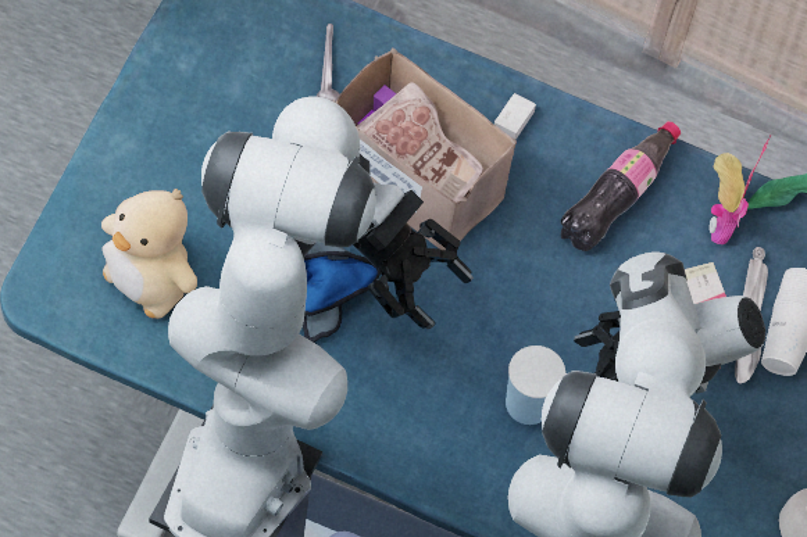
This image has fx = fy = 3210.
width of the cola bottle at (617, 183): 0.2 ft
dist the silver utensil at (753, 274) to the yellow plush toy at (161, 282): 2.9 ft
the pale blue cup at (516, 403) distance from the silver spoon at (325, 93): 1.9 ft
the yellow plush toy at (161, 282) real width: 0.4 ft
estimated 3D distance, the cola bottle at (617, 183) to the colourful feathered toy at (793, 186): 0.9 ft
